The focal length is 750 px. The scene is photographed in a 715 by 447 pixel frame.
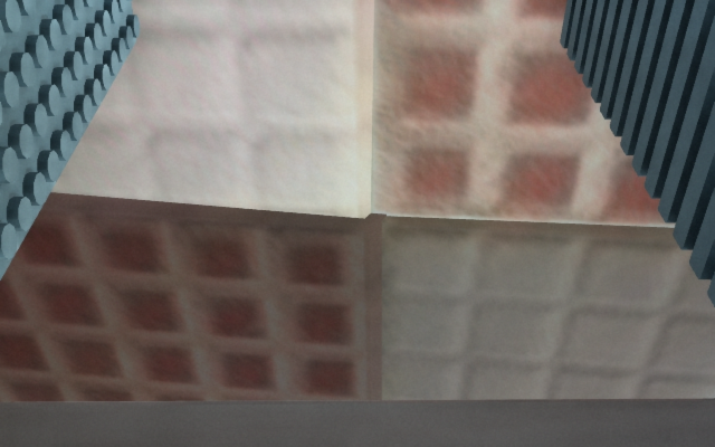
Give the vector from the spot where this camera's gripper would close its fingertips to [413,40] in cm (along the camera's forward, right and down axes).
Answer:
(2.8, 1.1, 0.5)

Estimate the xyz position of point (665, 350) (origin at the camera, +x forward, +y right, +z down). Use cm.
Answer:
(17.7, 7.2, 3.0)

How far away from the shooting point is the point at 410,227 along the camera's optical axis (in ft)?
0.531

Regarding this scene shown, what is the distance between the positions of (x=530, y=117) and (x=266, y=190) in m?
0.056

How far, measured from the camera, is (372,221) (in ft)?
0.530

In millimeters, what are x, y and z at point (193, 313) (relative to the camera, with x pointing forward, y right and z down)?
(188, -41, 22)

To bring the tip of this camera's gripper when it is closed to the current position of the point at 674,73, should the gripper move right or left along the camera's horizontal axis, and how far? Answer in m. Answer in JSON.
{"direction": "right", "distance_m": 0.032}

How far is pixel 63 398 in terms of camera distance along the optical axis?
0.220 m

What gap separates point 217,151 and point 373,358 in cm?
6.9

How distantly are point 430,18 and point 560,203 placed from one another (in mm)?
48

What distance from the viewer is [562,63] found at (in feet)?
0.439

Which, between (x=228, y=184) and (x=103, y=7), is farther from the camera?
(x=228, y=184)

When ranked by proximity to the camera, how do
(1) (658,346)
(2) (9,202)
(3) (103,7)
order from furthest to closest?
(1) (658,346)
(3) (103,7)
(2) (9,202)

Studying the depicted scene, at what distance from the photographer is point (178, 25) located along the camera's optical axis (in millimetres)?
137

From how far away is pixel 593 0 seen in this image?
0.095m

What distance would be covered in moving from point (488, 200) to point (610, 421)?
13.2 cm

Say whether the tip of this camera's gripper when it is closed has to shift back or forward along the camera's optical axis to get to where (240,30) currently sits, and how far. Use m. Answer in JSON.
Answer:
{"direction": "forward", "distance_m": 0.030}

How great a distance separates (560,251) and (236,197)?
0.070 m

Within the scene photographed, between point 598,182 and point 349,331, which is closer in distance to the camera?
point 598,182

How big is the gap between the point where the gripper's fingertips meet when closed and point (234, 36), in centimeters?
3.8

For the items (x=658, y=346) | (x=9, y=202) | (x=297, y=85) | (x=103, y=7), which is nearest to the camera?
(x=9, y=202)

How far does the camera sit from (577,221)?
0.156 metres

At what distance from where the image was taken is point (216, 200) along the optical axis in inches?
6.44

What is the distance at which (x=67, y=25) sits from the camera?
0.079 metres

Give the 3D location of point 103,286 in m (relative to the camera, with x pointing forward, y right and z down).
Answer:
(0.185, -0.062, 0.015)

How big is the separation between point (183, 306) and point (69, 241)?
0.102ft

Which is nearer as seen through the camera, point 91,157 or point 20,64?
point 20,64
